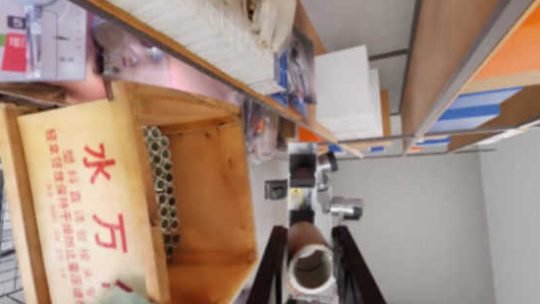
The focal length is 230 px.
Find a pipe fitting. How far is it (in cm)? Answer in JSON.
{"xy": [310, 273], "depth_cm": 15.5}
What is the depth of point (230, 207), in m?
0.601
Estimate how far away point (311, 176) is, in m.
0.255
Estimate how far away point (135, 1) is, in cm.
26.4
